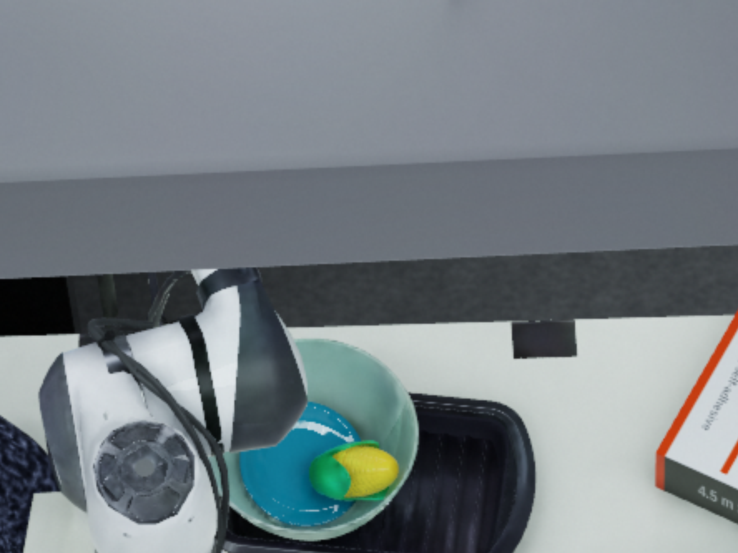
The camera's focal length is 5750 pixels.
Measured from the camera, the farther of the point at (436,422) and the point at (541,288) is the point at (541,288).
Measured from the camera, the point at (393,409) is 4.40 m away.
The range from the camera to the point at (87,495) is 3.90 m.
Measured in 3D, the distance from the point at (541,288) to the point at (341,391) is 0.99 m.
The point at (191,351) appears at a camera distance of 3.94 m.
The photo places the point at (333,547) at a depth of 4.38 m.
